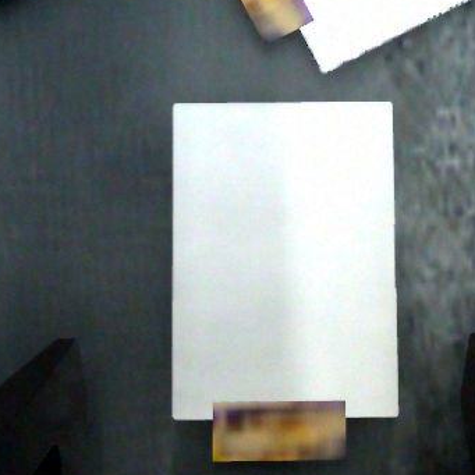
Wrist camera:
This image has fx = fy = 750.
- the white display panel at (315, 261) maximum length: 6.5 cm
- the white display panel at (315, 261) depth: 13.9 cm
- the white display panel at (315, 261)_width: 4.1 cm
